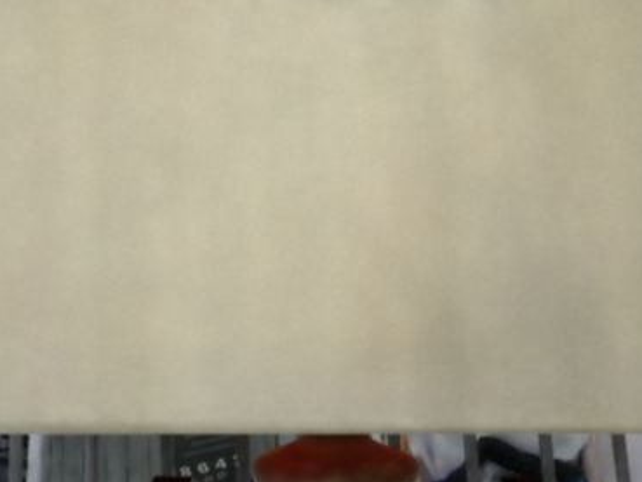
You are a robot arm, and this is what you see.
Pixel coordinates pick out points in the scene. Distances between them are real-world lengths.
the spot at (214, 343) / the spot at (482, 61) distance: 0.057 meters
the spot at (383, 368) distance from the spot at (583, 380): 0.028 meters
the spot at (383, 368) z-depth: 0.118 meters
